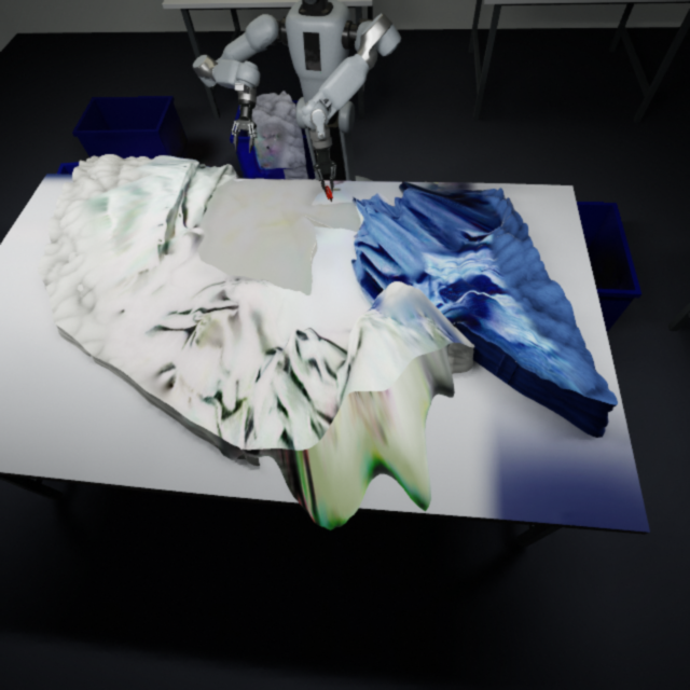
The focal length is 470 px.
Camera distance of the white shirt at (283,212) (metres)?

1.97

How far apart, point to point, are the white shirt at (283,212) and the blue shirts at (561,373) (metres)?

1.25

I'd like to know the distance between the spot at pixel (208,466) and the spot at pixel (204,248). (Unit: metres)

0.91

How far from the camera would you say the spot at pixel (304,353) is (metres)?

1.59

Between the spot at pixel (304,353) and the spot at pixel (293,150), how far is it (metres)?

2.02

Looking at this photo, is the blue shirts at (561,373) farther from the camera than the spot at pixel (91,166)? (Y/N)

N.

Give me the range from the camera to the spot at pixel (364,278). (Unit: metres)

1.78

